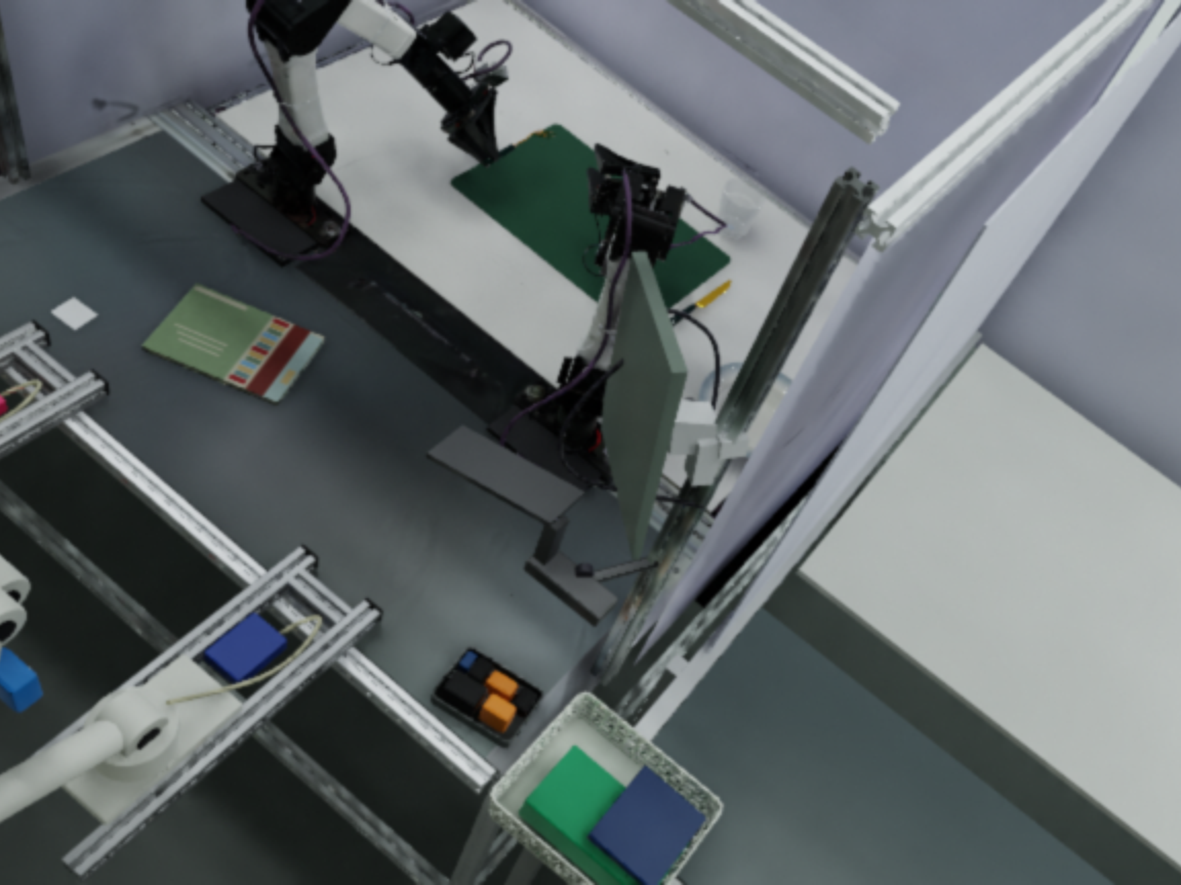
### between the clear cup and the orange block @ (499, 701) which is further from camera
The clear cup

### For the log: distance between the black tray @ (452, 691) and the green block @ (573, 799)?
0.7 ft

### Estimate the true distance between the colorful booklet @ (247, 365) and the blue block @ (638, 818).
2.9 ft

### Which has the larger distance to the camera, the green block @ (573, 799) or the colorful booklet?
The colorful booklet

